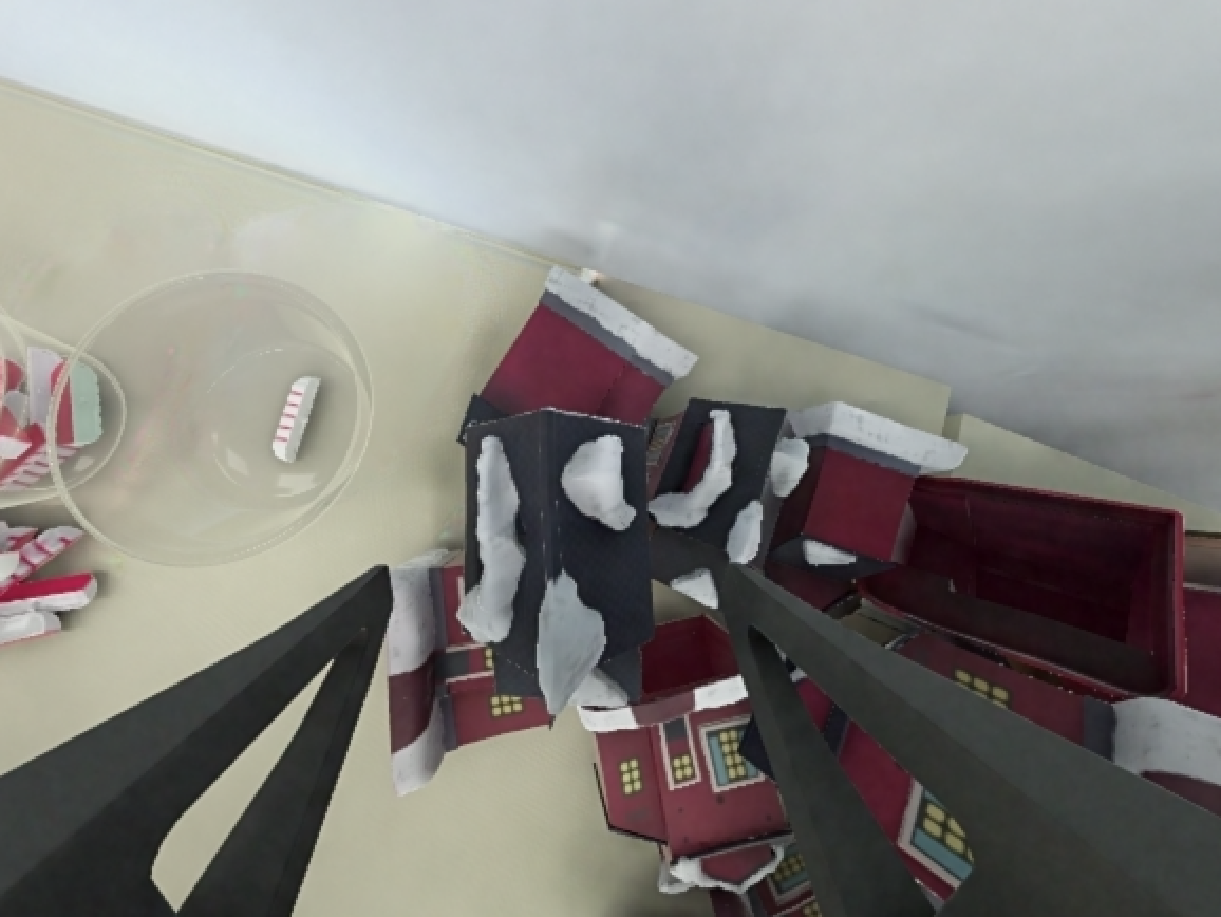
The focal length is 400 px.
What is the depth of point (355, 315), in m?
0.26
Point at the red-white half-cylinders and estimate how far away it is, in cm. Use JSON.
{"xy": [11, 628], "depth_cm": 21.2}
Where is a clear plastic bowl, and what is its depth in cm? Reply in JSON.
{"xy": [178, 383], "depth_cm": 23.1}
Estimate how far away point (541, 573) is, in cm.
9.1
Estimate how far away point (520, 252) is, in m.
0.28
